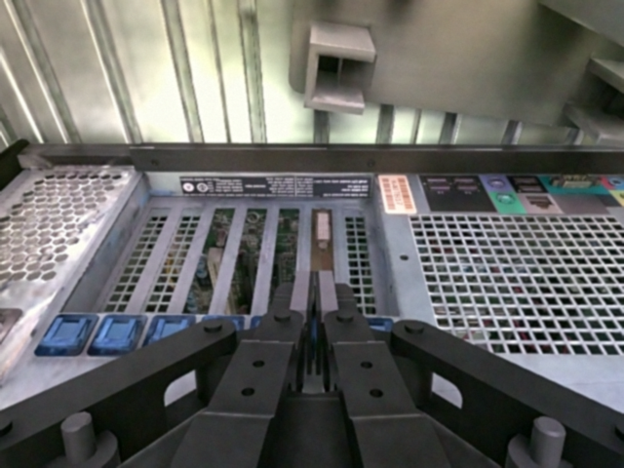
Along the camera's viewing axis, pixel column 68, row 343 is 6.1 inches out.
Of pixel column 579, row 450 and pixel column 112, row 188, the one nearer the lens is pixel column 579, row 450.
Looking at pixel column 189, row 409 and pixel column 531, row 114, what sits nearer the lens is pixel column 189, row 409.
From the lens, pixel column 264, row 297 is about 7.9 inches away.
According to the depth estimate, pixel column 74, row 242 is 8.2 inches from the camera.
